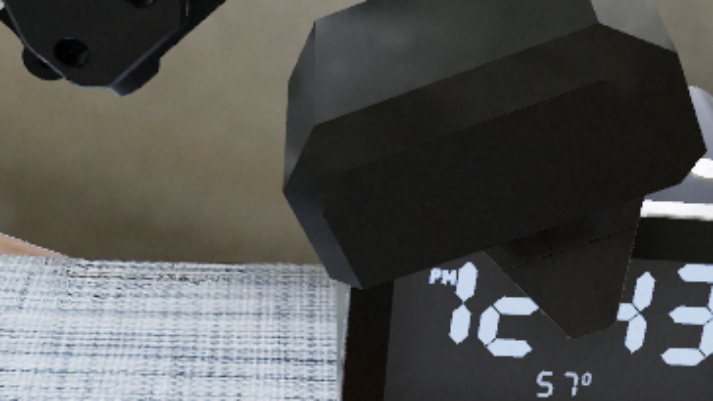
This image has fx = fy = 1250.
> How much extra depth does the point at (93, 290) have over the point at (555, 118)? No need to be exact.
0.23 m
> Depth order question: does the point at (510, 110) come after the point at (710, 22) going away from the camera? Yes or no?
No
> How much farther away does the point at (177, 378) sit than the point at (584, 243)? No need to be exact.
0.13 m
> What's the distance to the point at (570, 114) from the camera position? No need to be exact.
0.18 m
